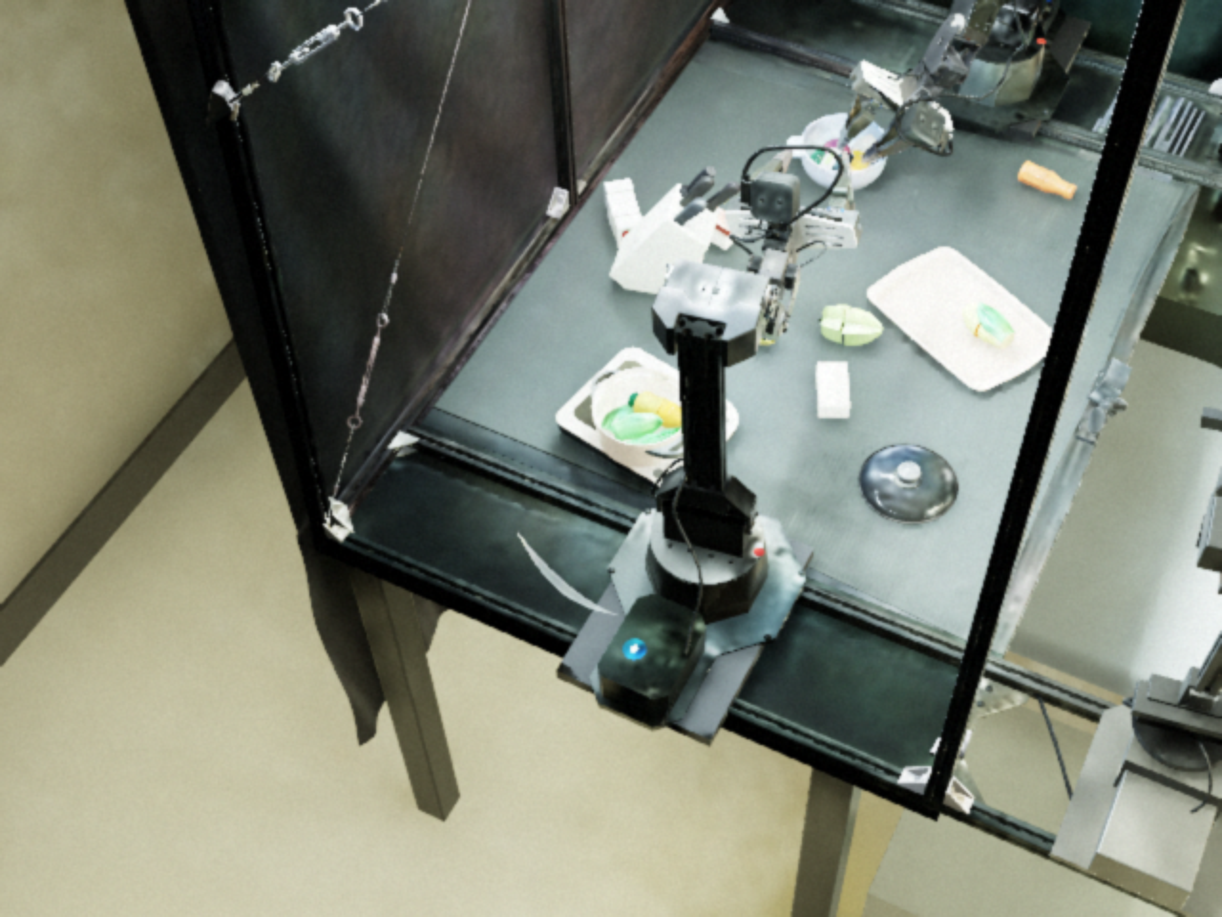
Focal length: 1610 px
Query: What's the pot lid's width? (Unit: metres) Round it. Return JSON.
Result: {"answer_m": 0.1}
Query: Camera distance of the white rectangular board at (x=921, y=289)? (Unit: metres) Round it. Return JSON.
Result: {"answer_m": 2.1}
